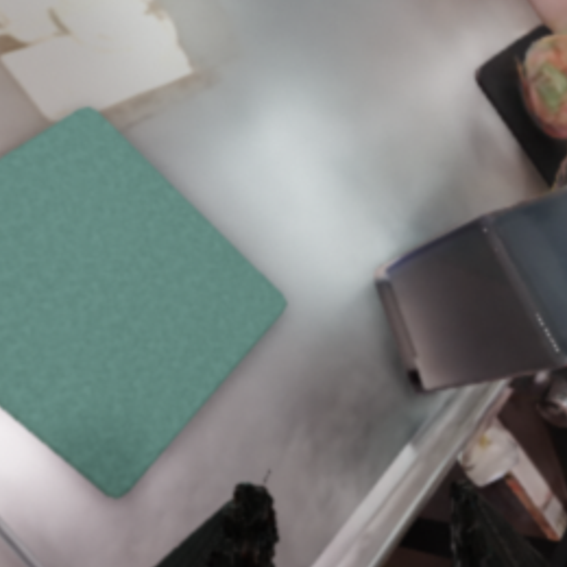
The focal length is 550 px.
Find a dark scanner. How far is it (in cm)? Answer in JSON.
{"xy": [541, 271], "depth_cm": 33.4}
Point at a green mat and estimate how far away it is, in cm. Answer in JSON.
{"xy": [83, 343], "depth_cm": 31.3}
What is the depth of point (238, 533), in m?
0.074
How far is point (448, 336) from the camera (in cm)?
37.6
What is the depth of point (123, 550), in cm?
30.1
